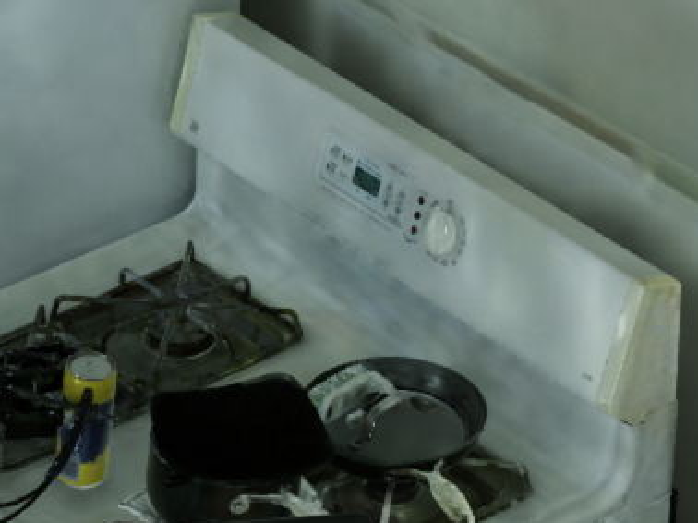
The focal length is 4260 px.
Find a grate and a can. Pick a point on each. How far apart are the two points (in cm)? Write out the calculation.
Grate: at (505, 464), depth ≈ 462.4 cm
Can: at (95, 377), depth ≈ 455.0 cm
Offset across the image ≈ 45.4 cm
Depth offset = 462.4 − 455.0 = 7.4 cm
Straight-line distance = √(offset across the image² + depth offset²) = √(45.4² + 7.4²) = 46.0 cm
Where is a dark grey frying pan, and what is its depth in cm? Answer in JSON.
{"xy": [409, 374], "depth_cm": 471.4}
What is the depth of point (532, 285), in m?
4.59
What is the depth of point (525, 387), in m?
4.71
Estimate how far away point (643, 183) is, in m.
4.76
